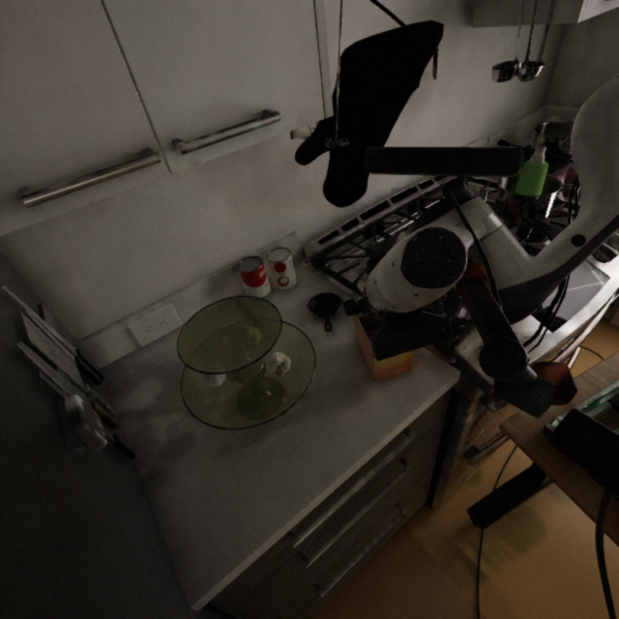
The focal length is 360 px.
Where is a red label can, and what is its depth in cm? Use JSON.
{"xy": [252, 266], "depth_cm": 102.3}
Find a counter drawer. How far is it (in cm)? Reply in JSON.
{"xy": [390, 483], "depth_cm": 86.5}
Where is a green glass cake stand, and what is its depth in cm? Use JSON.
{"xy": [214, 338], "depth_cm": 69.6}
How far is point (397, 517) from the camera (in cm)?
108.2
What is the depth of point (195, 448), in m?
0.753
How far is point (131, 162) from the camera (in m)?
0.472
